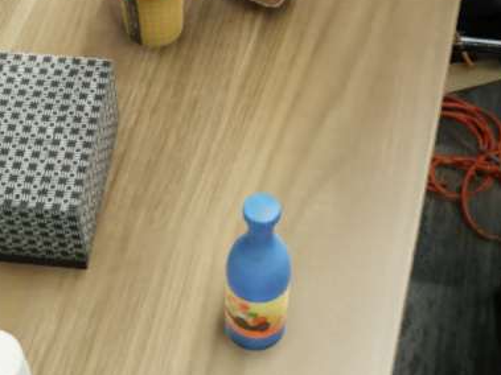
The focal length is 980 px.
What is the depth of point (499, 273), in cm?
180.6
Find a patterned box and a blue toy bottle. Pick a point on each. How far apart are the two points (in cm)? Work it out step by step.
Patterned box: pixel (50, 194), depth ≈ 51.2 cm
Blue toy bottle: pixel (255, 322), depth ≈ 50.3 cm
Offset in the image plane ≈ 12.6 cm
Depth offset = 51.2 − 50.3 = 0.9 cm
Distance = √(offset in the image plane² + depth offset²) = √(12.6² + 0.9²) = 12.6 cm
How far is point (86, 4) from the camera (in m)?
0.67
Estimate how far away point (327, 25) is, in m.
0.66
